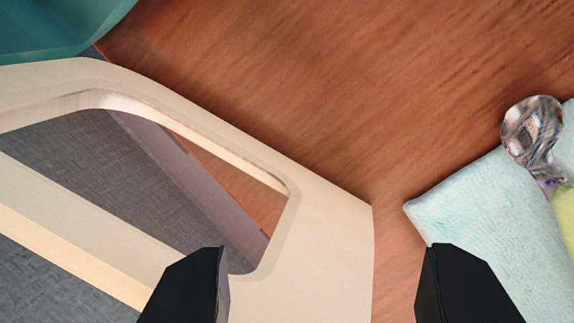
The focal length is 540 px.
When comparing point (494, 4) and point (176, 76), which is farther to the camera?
point (176, 76)

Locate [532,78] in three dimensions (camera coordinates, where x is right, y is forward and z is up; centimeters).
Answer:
(12.0, 25.9, 4.1)

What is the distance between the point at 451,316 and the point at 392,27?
7.75 inches

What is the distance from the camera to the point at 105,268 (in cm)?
13.9

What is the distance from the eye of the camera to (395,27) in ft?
0.864

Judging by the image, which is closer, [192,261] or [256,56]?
[192,261]

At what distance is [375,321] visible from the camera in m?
0.307

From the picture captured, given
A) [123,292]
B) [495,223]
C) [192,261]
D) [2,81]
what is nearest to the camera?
[192,261]

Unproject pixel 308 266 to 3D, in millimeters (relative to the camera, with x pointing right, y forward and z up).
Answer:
(8, 191, -37)

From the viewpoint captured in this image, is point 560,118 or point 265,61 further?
point 265,61

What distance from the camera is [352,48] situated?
0.883ft

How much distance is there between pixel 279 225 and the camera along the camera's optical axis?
21.2 centimetres

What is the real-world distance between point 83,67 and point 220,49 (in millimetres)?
66

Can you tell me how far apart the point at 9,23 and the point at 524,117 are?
0.765 feet

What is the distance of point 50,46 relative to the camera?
244 millimetres

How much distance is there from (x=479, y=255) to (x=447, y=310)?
0.200 meters

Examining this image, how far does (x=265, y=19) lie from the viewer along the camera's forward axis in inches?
10.71

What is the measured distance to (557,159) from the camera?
0.261 m

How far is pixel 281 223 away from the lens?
21.5 centimetres

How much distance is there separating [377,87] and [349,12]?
0.039 meters

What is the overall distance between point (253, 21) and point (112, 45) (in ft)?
0.250

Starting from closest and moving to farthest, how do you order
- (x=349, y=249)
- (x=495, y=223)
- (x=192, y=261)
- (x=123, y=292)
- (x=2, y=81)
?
1. (x=192, y=261)
2. (x=123, y=292)
3. (x=2, y=81)
4. (x=349, y=249)
5. (x=495, y=223)

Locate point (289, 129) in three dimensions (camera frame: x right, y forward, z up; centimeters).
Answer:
(0.1, 28.5, 1.7)
